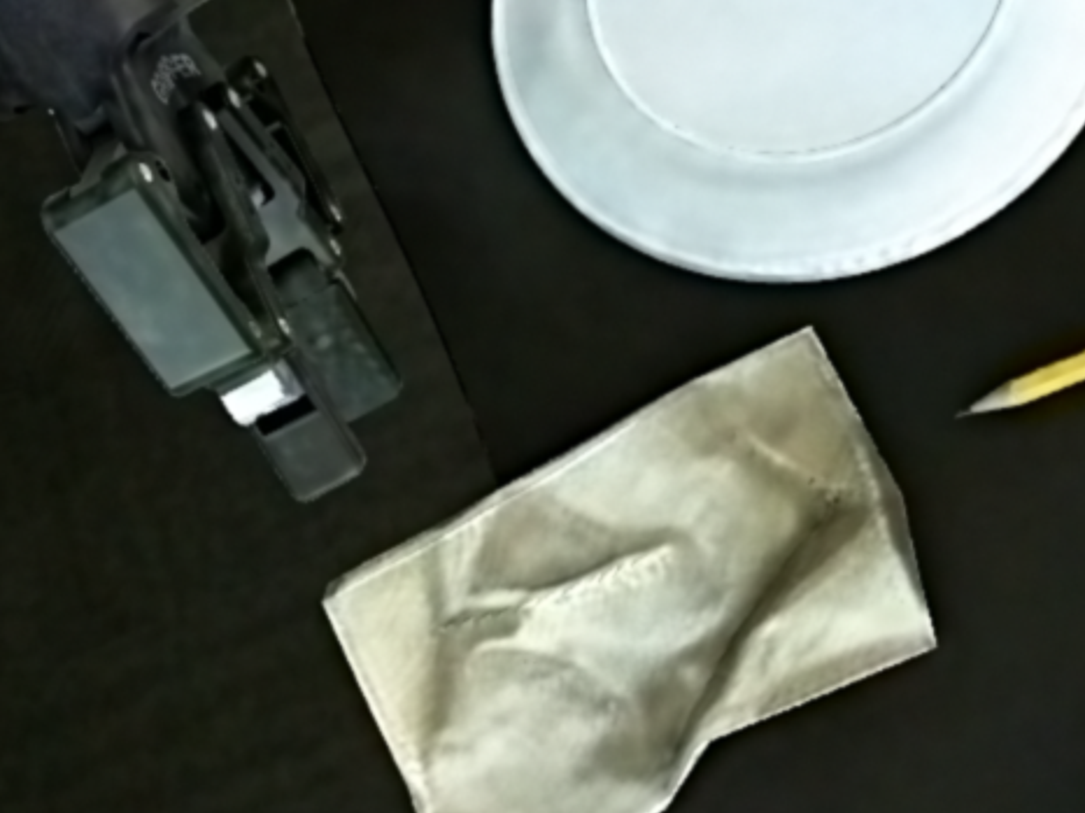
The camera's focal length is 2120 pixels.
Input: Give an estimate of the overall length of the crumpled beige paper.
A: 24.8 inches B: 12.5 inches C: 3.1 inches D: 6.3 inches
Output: D
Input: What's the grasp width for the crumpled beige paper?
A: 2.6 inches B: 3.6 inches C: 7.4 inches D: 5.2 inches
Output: B
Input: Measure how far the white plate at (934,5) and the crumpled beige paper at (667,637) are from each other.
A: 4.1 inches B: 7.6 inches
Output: B
